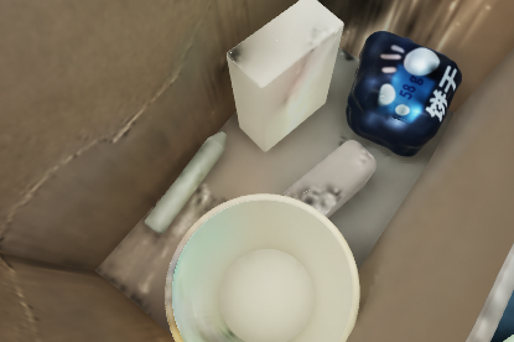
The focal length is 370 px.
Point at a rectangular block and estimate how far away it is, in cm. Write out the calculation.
Position in the image: (294, 73)
Edge pixels: (236, 110), (342, 22)
Size in the image = sqrt((342 - 236)^2 + (110 - 22)^2) = 138 px
True size ≈ 7.5 cm
Distance = focal length * true size / size in the image = 370 * 7.5 / 138 = 20.1 cm
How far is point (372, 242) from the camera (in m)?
0.22
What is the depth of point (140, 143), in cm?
17.6
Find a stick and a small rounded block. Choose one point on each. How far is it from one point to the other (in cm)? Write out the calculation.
Stick: at (203, 164), depth ≈ 22.2 cm
Small rounded block: at (339, 179), depth ≈ 19.9 cm
Gap across the image ≈ 7.9 cm
Depth gap = 22.2 - 19.9 = 2.3 cm
Straight-line distance = sqrt(gap across the image^2 + depth gap^2) = sqrt(7.9^2 + 2.3^2) = 8.2 cm
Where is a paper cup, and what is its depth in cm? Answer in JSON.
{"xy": [279, 291], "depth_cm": 20.7}
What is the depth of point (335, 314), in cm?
15.8
